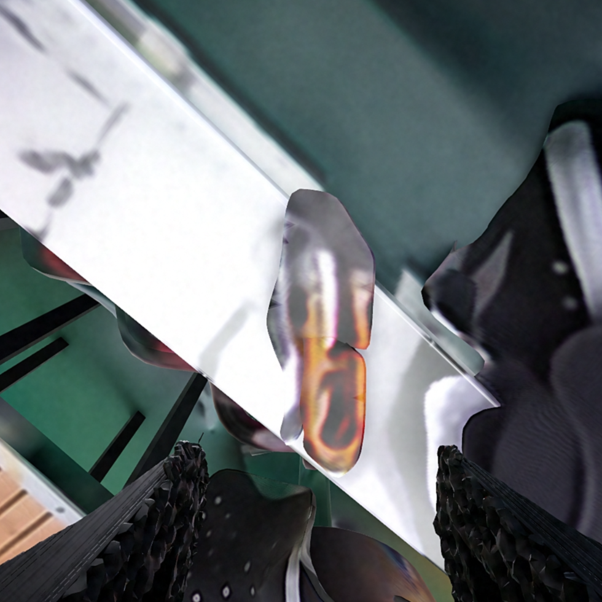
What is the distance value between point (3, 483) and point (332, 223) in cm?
46.7

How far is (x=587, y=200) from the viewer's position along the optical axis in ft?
0.461

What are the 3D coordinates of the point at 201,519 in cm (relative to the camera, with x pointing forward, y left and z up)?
(9.5, 2.3, -5.0)

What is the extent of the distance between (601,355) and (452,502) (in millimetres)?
107

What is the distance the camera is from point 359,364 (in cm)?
14.5

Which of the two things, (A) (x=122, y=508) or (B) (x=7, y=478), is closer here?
(A) (x=122, y=508)

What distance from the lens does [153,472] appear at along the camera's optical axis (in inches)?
3.08

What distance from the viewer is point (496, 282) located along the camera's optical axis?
0.165 m

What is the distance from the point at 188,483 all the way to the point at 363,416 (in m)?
0.079

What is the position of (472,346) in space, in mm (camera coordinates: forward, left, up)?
(152, -62, -16)

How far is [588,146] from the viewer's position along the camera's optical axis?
0.466 feet

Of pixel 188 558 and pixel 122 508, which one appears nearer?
pixel 122 508

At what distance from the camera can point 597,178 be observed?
0.138 meters

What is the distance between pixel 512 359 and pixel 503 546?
4.35 inches

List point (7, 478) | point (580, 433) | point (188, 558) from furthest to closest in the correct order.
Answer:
point (7, 478), point (580, 433), point (188, 558)

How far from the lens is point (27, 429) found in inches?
16.57

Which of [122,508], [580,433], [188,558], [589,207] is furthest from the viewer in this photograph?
[580,433]

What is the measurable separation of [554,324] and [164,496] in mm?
158

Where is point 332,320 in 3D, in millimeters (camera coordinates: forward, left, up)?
(143, -11, -7)

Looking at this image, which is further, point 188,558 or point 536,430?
point 536,430

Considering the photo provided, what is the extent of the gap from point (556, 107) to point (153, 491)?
0.176 meters

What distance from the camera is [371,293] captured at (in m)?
0.138

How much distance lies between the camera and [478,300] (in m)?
0.160
